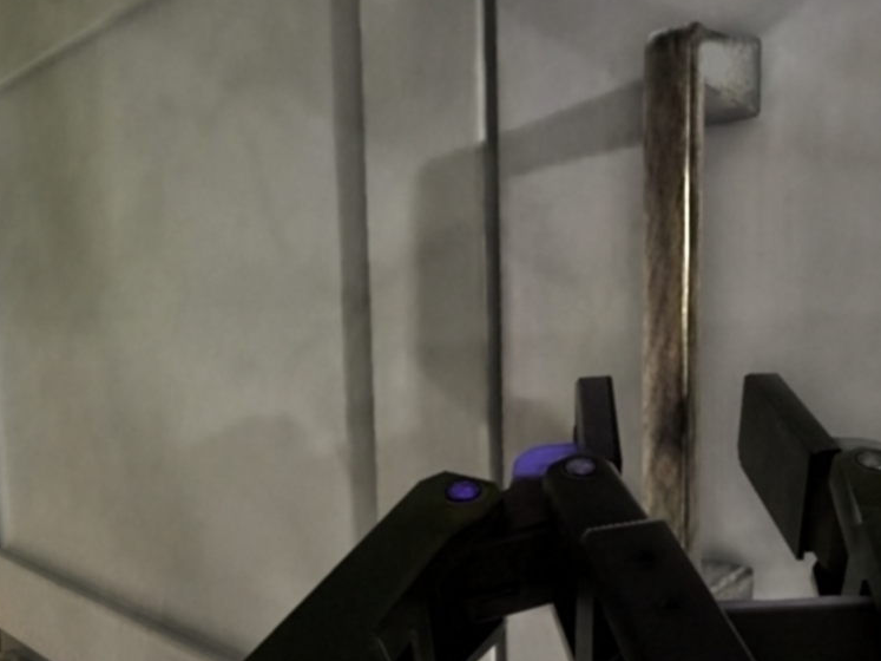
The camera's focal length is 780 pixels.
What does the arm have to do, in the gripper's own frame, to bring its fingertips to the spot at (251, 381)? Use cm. left by 15.8 centimeters, down by 7.1 centimeters, forward by 17.8 centimeters
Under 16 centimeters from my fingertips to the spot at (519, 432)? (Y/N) Y
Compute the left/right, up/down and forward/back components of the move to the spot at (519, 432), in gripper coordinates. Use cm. left by 3.5 centimeters, down by 4.0 centimeters, forward by 6.5 centimeters
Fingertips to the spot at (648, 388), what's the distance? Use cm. 1.0 centimeters
